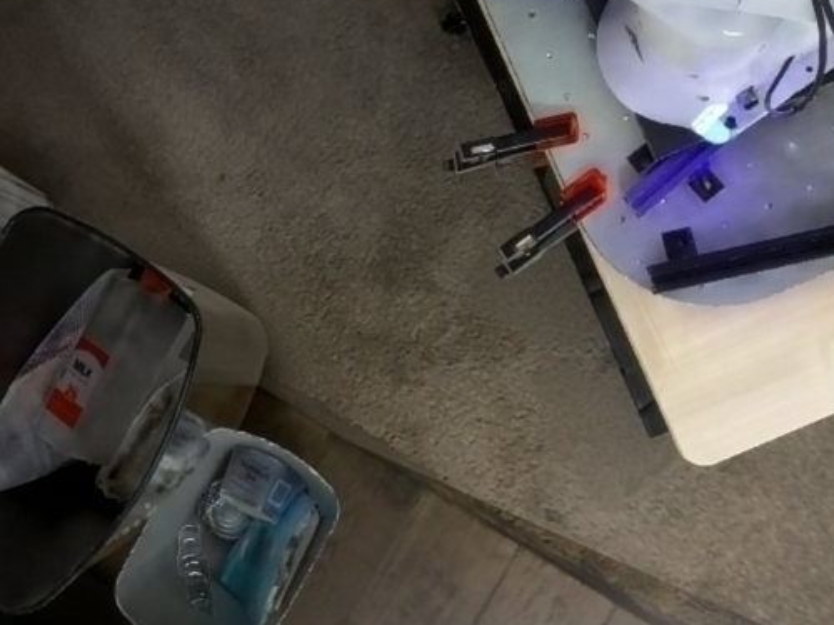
the milk jug at column 110, row 345 length estimate (m): 0.23
the plastic tub physical width (m): 0.09
the milk jug at column 110, row 345 measured width (m): 0.11
